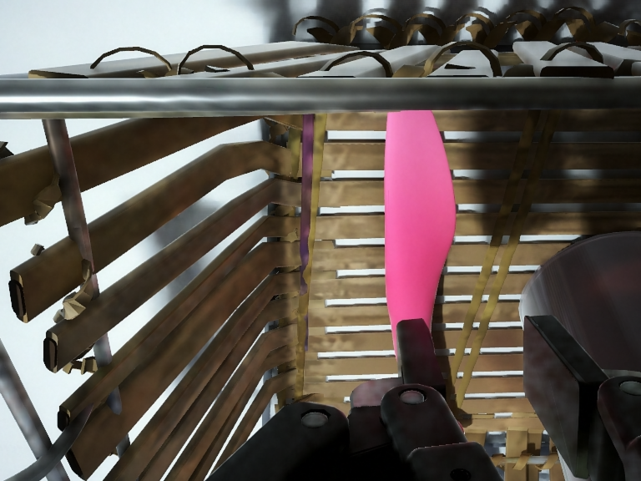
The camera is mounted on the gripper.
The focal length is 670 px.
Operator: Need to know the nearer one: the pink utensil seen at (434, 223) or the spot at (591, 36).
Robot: That's the spot at (591, 36).
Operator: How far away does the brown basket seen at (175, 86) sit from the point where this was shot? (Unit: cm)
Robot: Depth: 8.1 cm.
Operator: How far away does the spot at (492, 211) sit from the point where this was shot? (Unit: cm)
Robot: Roughly 22.0 cm.
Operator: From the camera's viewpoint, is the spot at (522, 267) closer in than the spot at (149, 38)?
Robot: Nope.
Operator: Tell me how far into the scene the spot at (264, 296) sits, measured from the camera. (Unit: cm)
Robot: 22.4 cm or so.
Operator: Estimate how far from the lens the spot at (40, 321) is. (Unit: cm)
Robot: It's about 25.3 cm away.
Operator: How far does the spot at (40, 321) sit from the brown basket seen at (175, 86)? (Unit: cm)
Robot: Roughly 19.9 cm in a straight line.
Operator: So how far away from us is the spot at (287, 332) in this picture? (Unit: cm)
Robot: Depth: 25.3 cm.
